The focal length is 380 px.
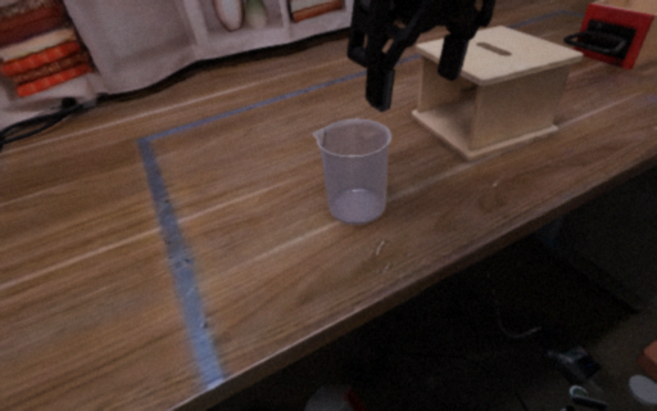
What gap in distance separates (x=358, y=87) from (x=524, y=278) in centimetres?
107.4

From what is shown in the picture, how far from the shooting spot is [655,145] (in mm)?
497

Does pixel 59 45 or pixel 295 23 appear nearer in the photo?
pixel 59 45

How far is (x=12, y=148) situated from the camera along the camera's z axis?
25.25 inches

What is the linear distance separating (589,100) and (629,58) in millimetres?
163

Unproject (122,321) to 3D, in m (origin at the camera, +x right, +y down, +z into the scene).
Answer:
(-0.191, 0.108, 0.355)

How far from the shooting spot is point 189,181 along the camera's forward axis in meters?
0.522

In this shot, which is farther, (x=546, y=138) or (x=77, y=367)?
(x=546, y=138)

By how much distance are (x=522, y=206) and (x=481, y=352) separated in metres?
0.937

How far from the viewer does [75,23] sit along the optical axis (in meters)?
0.654

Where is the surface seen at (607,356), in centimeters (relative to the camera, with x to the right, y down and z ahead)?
(84.8, 45.8, 115.9)

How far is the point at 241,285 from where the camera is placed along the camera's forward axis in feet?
1.233

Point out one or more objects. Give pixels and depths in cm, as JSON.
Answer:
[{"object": "translucent measuring cup", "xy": [365, 202], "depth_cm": 40.2}, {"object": "light wooden box", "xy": [520, 90], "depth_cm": 47.2}]

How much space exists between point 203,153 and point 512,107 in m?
0.435

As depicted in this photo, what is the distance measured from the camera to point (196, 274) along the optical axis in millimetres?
392

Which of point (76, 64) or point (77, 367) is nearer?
point (77, 367)

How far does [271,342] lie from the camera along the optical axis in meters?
0.326

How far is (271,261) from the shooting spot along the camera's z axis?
0.397 metres
